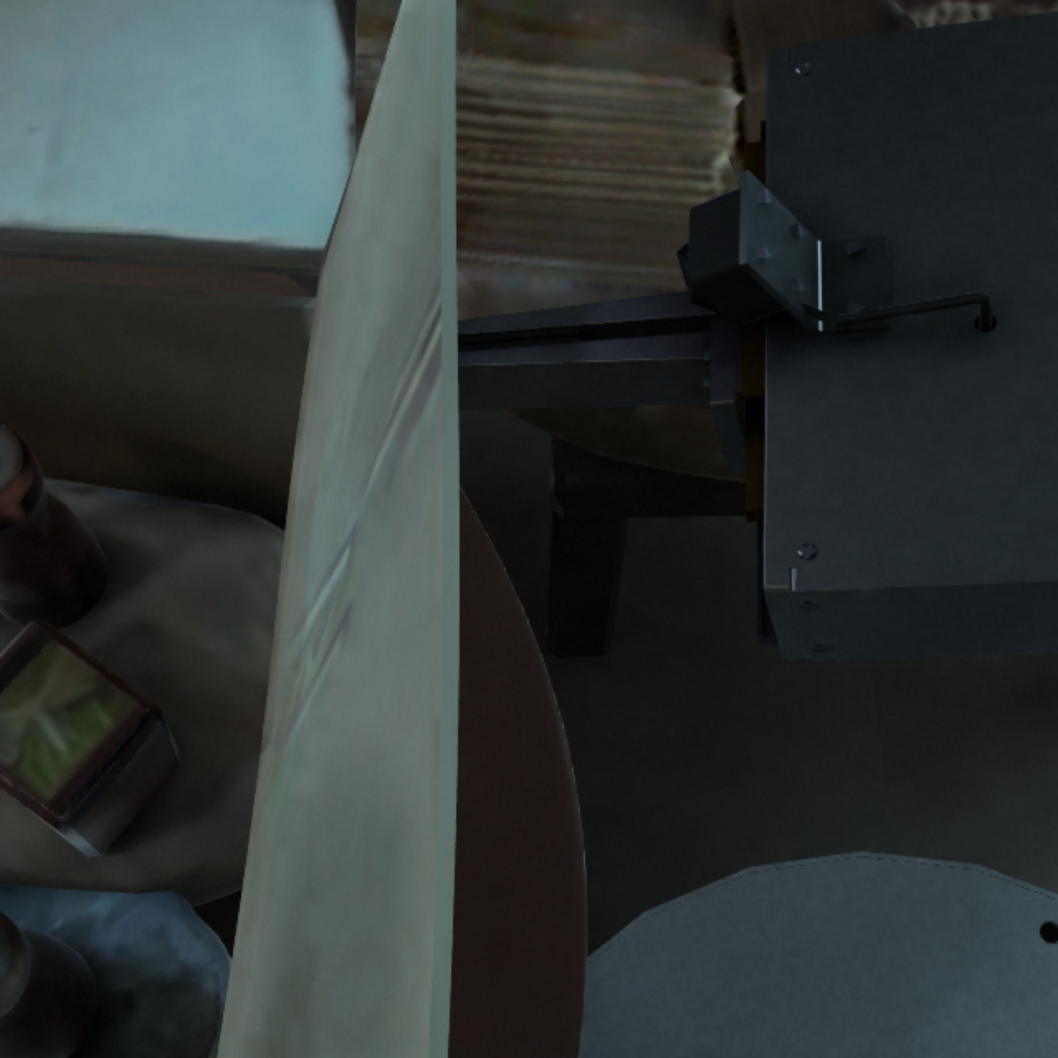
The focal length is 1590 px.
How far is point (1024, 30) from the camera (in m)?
0.419
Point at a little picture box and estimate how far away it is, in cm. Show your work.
Location: (88, 771)
Edge pixels: (16, 801), (117, 674)
Span in pixels = √((117 − 16)² + (801 − 674)²) = 162 px
Real span ≈ 6.0 cm
Distance = focal length × real span ÷ span in pixels = 1590 × 6.0 ÷ 162 = 58.9 cm
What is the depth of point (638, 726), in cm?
122.3
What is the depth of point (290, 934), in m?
0.406
